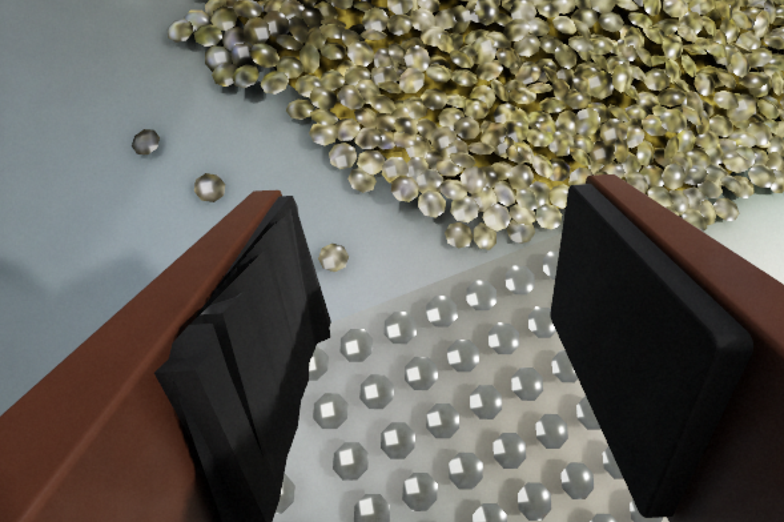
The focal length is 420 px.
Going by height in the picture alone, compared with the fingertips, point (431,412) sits lower.
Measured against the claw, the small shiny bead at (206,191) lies left.
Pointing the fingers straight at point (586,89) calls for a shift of 80 millimetres right and 4 millimetres up.
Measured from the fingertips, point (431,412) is 111 millimetres away.
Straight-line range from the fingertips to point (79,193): 187 millimetres.
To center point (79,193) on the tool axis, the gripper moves 147 millimetres left and 30 millimetres down.
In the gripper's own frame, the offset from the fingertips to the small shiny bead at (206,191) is 93 millimetres left, 30 millimetres down and 113 millimetres forward.
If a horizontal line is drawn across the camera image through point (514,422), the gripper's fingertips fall above it.
